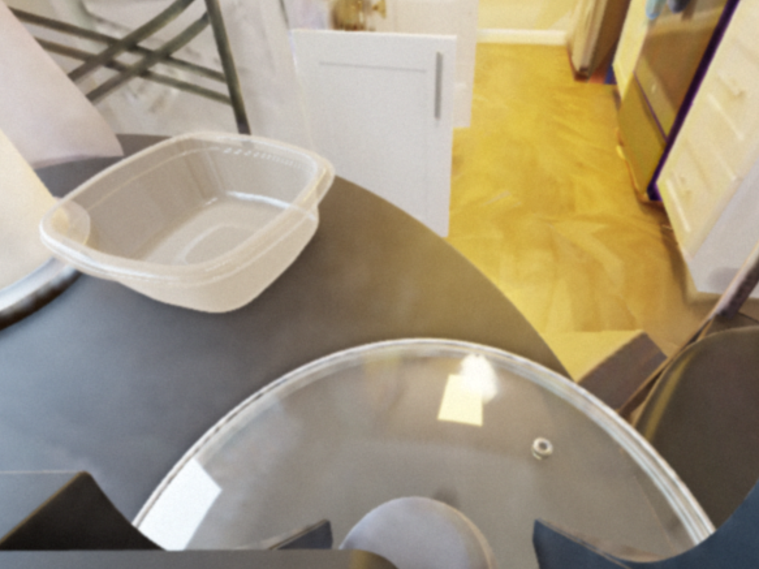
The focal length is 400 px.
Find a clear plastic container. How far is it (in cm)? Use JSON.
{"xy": [241, 206], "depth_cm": 37.0}
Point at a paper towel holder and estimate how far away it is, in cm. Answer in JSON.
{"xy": [9, 307], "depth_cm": 27.2}
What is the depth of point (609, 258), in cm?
142.5
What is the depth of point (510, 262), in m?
1.417
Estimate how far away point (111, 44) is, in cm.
83.9
